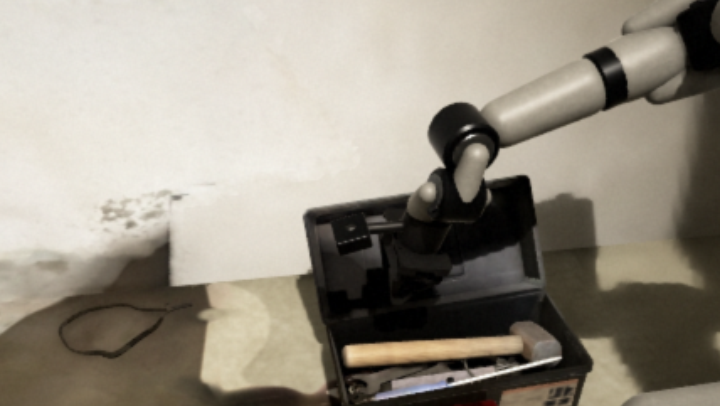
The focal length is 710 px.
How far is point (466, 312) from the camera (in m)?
1.04
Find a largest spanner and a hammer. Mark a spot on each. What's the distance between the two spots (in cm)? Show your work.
Largest spanner: at (394, 374), depth ~ 100.8 cm
Hammer: at (357, 356), depth ~ 97.1 cm
Difference in the image plane ~ 6.1 cm
Depth difference = 100.8 - 97.1 = 3.7 cm
Straight-line distance = sqrt(difference in the image plane**2 + depth difference**2) = sqrt(6.1**2 + 3.7**2) = 7.1 cm
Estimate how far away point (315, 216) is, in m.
1.06
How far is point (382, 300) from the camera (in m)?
1.11
